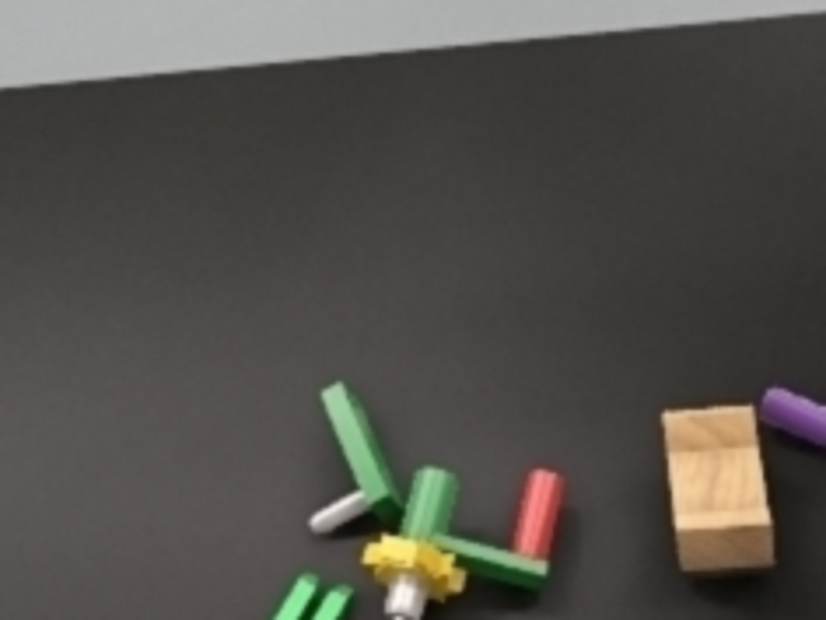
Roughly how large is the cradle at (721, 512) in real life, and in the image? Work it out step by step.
Real size ~ 6.5 cm
Edge pixels: (710, 410), (728, 574)
Apparent size = sqrt((728 - 710)**2 + (574 - 410)**2) = 165 px
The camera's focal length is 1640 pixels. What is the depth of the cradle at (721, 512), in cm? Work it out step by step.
Depth = focal length * real size / apparent size = 1640 * 6.5 / 165 = 64.6 cm
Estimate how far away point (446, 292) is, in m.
0.795
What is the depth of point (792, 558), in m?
0.656
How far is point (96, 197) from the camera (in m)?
0.902
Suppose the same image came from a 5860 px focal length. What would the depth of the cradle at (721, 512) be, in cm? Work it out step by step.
Depth = focal length * real size / apparent size = 5860 * 6.5 / 165 = 230.8 cm
